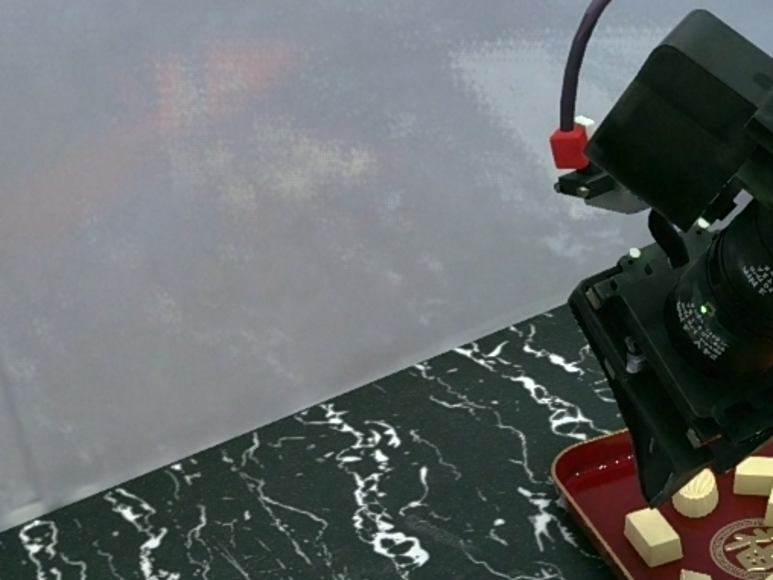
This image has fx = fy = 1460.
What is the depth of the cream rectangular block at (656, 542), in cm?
86.2
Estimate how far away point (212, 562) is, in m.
0.909
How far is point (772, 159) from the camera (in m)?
0.566
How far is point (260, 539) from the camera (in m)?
0.920
